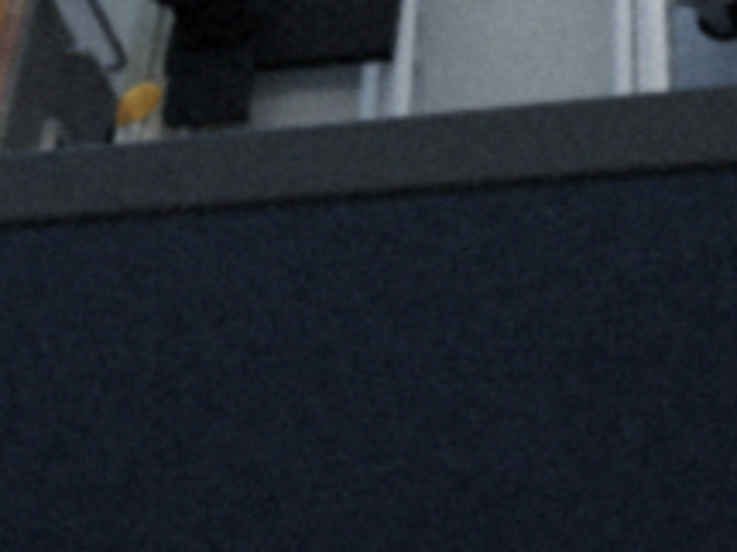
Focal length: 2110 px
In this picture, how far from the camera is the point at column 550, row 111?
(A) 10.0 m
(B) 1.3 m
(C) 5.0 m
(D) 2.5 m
(B)
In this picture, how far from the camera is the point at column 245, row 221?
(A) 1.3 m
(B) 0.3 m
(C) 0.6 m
(A)
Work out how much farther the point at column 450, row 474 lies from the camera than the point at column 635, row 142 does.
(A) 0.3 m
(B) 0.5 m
(A)
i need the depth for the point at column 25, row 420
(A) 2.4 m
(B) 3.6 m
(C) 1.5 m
(C)
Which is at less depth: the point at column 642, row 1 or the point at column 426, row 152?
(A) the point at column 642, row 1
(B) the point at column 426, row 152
(B)
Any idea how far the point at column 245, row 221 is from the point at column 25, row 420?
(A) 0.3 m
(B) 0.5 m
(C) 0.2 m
(A)
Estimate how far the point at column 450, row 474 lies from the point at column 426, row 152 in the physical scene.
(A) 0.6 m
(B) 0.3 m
(B)
